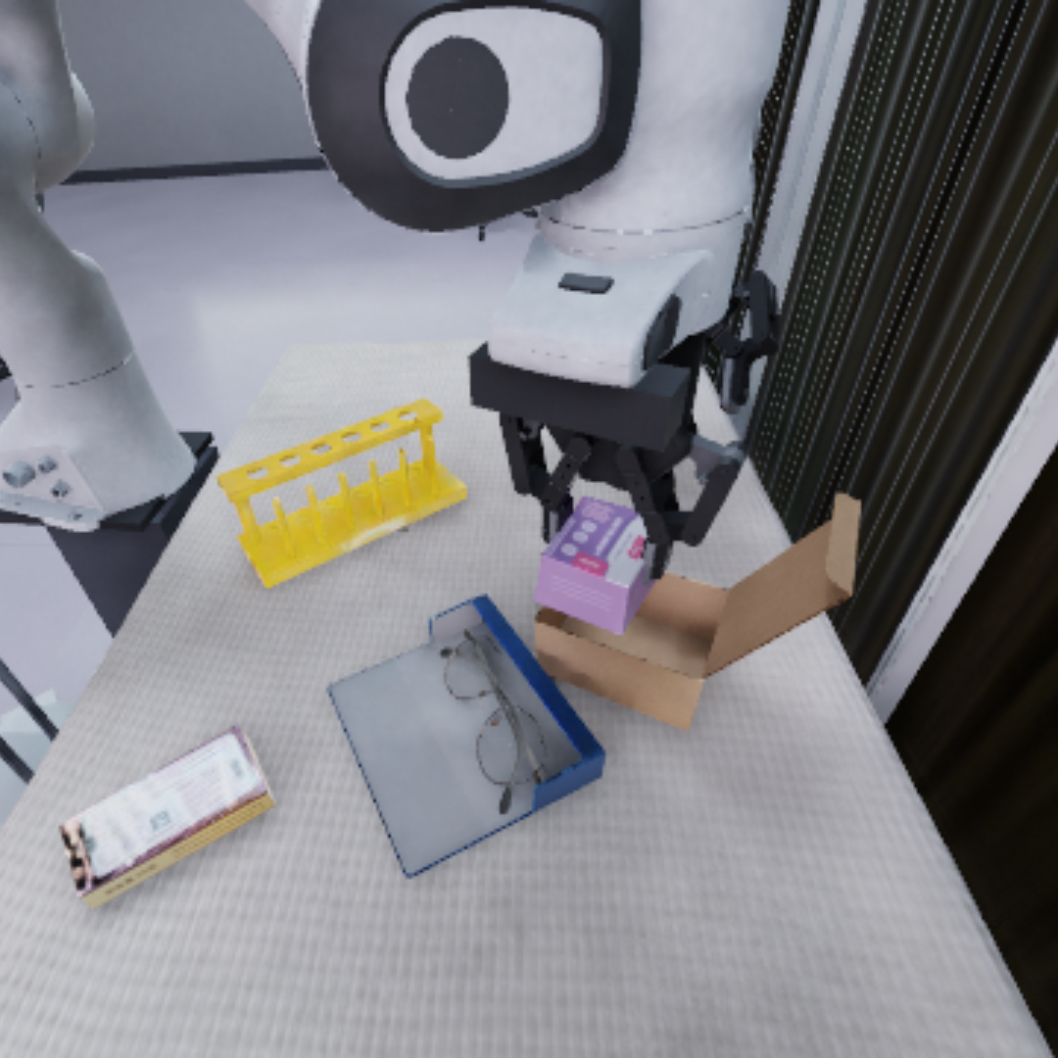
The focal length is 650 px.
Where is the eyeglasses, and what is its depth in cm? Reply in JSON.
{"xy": [501, 736], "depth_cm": 43.3}
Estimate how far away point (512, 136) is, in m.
0.211
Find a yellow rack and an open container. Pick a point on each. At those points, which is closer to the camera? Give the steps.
Yellow rack: pixel (271, 545), depth ≈ 59.8 cm
Open container: pixel (433, 730), depth ≈ 45.5 cm
Compare the depths: 45.5 < 59.8
Closer: open container
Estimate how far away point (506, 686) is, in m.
0.479
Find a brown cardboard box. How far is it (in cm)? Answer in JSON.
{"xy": [821, 568], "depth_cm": 36.5}
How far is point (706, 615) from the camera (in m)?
0.489
